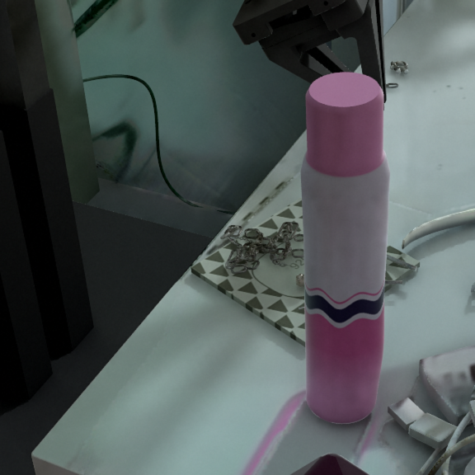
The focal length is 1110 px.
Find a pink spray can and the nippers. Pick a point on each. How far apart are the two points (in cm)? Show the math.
Pink spray can: at (355, 347), depth ≈ 51.1 cm
Nippers: at (453, 218), depth ≈ 65.1 cm
Difference in the image plane ≈ 10.3 cm
Depth difference = 65.1 - 51.1 = 14.0 cm
Straight-line distance = sqrt(difference in the image plane^2 + depth difference^2) = sqrt(10.3^2 + 14.0^2) = 17.4 cm
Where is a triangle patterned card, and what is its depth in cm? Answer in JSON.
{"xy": [274, 285], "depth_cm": 62.4}
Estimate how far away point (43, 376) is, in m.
1.35
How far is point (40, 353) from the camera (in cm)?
133.3
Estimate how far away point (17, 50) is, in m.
1.16
